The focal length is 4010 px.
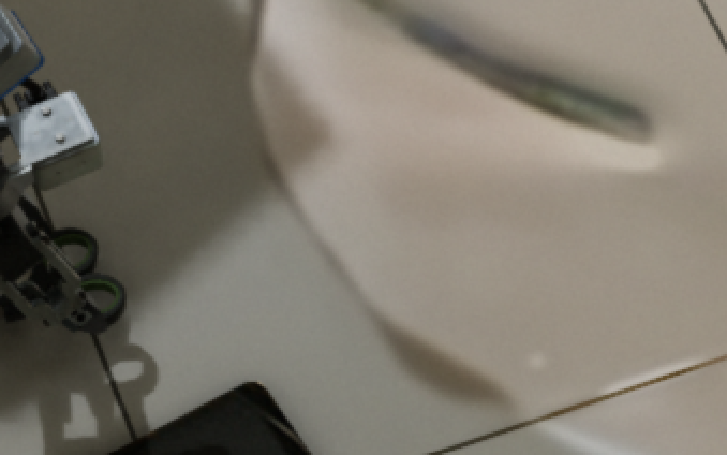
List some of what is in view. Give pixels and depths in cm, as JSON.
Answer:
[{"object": "black rectangular slab", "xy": [251, 449], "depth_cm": 229.9}]

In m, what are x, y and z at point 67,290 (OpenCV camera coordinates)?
(-0.167, 0.036, 2.255)

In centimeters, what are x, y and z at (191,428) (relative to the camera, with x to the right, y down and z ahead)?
(-9.9, 11.5, 230.9)

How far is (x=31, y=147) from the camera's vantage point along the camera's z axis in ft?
7.27

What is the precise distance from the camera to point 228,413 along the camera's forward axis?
231.4cm

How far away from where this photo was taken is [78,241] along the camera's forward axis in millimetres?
2368

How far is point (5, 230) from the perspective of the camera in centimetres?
222.8

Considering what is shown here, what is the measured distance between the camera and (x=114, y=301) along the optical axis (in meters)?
2.34

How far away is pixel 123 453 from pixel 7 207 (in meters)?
0.17

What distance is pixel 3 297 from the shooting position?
233.9cm

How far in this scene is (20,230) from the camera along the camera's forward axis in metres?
2.23

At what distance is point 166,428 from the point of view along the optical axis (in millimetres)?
2310
